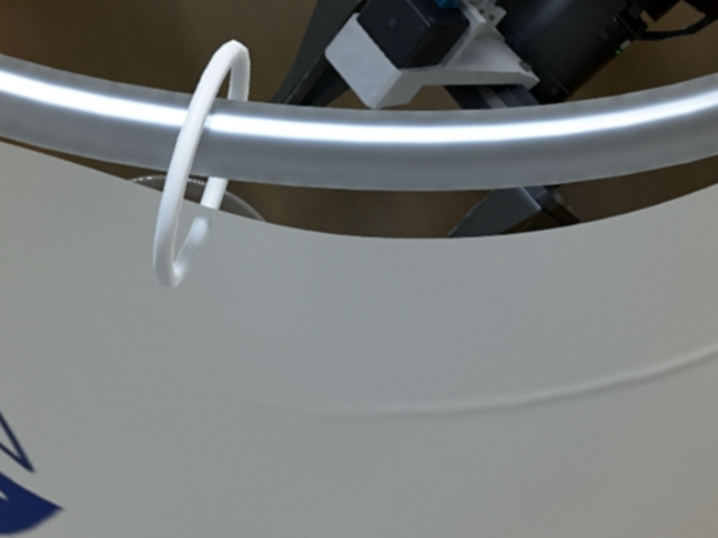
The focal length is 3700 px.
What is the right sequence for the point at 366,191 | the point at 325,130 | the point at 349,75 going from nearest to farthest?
the point at 325,130
the point at 349,75
the point at 366,191

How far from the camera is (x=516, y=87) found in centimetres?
150.5

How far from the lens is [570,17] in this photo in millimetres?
1512

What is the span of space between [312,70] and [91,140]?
0.821 meters

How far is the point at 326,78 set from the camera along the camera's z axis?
1.579 meters

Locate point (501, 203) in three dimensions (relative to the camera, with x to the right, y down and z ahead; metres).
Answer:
(0.058, -0.027, 1.500)

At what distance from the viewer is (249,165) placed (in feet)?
2.392

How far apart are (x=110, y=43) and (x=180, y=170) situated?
1008 mm

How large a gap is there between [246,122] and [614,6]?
79.9 cm

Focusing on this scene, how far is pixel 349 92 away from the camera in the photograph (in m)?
1.713

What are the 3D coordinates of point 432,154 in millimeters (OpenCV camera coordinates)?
(14, -22, 727)

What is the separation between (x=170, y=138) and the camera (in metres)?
0.728

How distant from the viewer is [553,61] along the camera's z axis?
1.517m

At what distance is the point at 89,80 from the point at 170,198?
0.102 feet

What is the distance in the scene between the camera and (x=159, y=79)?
67.49 inches

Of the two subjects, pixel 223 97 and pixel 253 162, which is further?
pixel 223 97

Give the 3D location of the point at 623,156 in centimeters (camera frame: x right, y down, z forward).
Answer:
(5.2, -2.2, 73.0)

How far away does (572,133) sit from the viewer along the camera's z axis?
2.389 ft

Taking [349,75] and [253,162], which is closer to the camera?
[253,162]

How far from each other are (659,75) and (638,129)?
0.996 m

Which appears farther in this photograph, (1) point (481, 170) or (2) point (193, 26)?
(2) point (193, 26)

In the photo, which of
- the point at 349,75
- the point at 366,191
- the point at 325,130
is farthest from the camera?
the point at 366,191

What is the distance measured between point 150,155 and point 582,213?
3.172 feet
